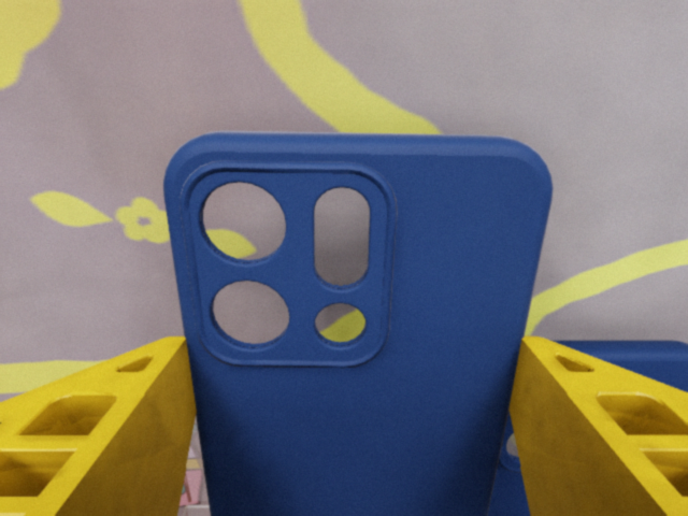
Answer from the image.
Query: What depth would a depth sensor at the camera report for point <478, 309>? Measure in inches.
Result: Looks like 3.5 inches.
Query: Does the gap between the lens and point <183, 373> exceed 2 inches?
Result: yep
Query: how far away is point <137, 513> from the camera in this shot
Measure in inches.
Result: 2.9 inches.
Query: Is point <421, 416> at a shallower depth than point <576, 464>?
Result: nope
Query: the depth at point <196, 396>? Measure in inches.
Result: The depth is 3.8 inches.
Query: Distance of point <300, 183> from the lens? Measure in inches.
Result: The depth is 3.0 inches.
